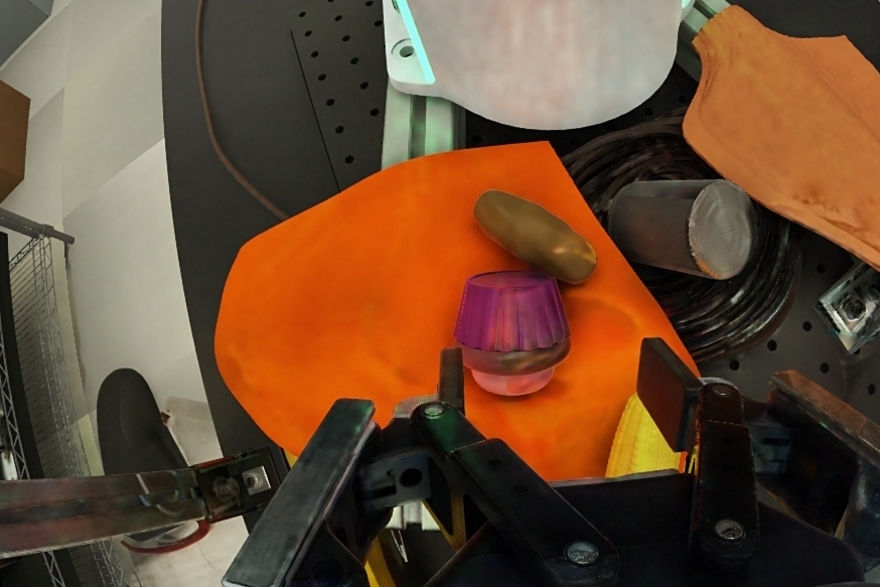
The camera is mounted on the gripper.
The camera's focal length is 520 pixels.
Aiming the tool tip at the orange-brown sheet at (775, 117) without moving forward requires 131 mm right and 93 mm up.
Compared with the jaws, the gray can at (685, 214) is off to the right.
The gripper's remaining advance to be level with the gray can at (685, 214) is 38 mm.
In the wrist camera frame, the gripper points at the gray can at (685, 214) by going up.
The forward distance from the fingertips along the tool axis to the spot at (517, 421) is 30 mm.
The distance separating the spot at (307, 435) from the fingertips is 103 mm.
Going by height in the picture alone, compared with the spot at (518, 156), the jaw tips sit lower.
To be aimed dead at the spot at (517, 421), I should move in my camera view down.
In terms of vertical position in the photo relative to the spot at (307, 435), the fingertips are further up.
